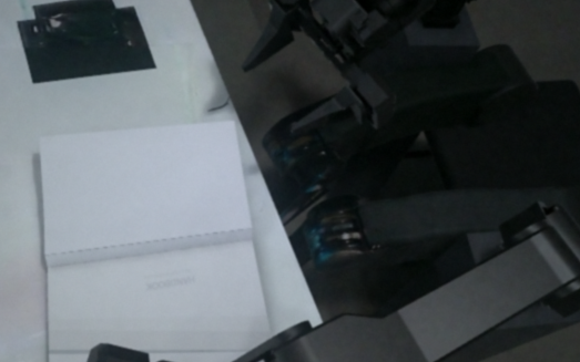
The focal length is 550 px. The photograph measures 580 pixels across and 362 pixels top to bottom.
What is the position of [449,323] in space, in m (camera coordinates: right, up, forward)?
(0.096, -0.086, 0.336)

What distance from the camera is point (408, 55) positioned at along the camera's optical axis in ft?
3.300

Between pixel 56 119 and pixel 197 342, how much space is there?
1.058 ft

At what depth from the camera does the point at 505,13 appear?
2.014 metres

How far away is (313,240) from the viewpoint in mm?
898

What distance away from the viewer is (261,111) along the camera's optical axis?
162.7 centimetres

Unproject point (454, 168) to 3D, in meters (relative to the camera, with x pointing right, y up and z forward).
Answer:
(0.323, 0.024, 1.093)

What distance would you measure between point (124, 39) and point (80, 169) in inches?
8.94

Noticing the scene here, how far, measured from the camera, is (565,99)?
4.045 ft

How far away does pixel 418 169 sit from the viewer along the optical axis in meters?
1.625

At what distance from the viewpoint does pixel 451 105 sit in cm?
105.2

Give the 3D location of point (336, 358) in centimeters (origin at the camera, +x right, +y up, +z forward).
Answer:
(2.6, -9.8, 30.8)

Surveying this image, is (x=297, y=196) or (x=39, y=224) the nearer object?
(x=39, y=224)

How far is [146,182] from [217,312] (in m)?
0.162

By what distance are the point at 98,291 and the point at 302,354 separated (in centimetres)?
33.0

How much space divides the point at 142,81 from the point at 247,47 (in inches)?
41.97

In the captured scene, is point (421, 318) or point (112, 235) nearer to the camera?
point (421, 318)

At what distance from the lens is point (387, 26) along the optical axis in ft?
1.682

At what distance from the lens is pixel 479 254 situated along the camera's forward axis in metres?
0.805

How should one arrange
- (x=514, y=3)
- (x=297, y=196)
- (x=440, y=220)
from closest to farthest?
1. (x=440, y=220)
2. (x=297, y=196)
3. (x=514, y=3)

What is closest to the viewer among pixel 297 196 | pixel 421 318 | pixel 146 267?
pixel 421 318

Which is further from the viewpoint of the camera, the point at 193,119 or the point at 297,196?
the point at 297,196

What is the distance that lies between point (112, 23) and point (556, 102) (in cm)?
95.7
